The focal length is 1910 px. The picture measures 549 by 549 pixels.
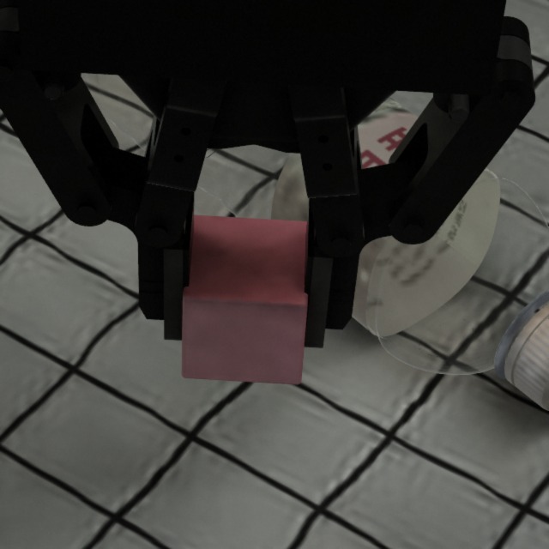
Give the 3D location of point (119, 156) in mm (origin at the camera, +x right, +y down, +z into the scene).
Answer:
(-40, -30, 490)

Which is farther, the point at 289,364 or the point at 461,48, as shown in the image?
the point at 289,364

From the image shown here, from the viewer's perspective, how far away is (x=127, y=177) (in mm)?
486

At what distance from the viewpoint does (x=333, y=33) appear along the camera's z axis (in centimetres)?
35.7

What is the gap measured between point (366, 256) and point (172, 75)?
0.223 m

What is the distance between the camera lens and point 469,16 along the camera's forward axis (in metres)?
0.353

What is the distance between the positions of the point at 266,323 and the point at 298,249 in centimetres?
2.3

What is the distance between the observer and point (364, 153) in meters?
0.591

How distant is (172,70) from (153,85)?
9.0 centimetres

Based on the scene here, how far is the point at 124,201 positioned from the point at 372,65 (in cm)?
13.8

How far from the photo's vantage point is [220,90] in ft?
1.452

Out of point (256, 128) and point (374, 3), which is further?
point (256, 128)

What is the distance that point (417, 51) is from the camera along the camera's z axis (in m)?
0.359

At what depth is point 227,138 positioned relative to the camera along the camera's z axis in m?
0.465

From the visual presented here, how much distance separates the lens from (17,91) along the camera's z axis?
17.89 inches

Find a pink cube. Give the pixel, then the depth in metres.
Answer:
[262, 281], 0.504 metres

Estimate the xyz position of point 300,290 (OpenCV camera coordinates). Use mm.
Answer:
(7, 4, 502)
